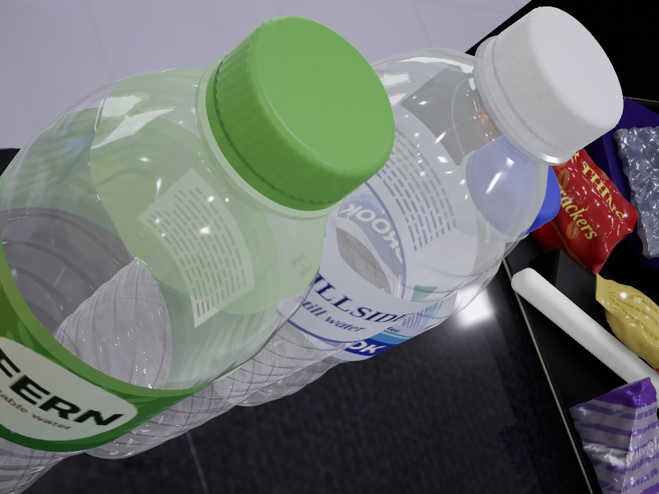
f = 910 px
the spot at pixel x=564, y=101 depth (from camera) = 184 millimeters
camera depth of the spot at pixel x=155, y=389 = 176 millimeters
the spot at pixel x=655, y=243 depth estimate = 597 millimeters
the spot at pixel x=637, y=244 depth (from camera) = 606 millimeters
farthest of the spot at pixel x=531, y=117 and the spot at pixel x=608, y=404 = The spot at pixel x=608, y=404
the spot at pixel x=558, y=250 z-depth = 550 millimeters
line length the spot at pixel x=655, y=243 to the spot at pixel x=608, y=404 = 137 millimeters
